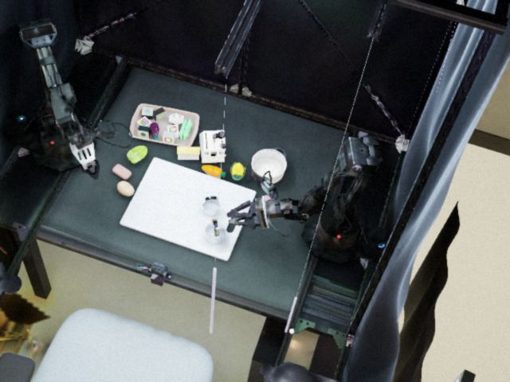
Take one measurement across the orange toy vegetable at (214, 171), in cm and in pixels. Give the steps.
Physical size ~ 8.4 cm
Edge pixels: (201, 167), (225, 175)
Size in the image = sqrt((225 - 201)**2 + (175 - 167)**2) = 25 px
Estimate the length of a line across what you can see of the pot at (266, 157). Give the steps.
Physical size ~ 11.4 cm
Edge pixels: (251, 165), (286, 165)
Size in the image = 286 - 251 = 35 px
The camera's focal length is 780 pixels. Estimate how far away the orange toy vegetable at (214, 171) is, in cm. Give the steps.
Depth = focal length * physical size / size in the image = 780 * 8.4 / 25 = 262.1 cm
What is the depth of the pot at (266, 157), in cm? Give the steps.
Depth = focal length * physical size / size in the image = 780 * 11.4 / 35 = 254.1 cm
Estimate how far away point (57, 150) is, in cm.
248.8
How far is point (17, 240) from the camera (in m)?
2.737
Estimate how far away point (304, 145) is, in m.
2.678
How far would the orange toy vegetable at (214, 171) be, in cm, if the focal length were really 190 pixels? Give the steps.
Depth = focal length * physical size / size in the image = 190 * 8.4 / 25 = 63.8 cm
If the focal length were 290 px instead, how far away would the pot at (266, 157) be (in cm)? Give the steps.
Depth = focal length * physical size / size in the image = 290 * 11.4 / 35 = 94.5 cm
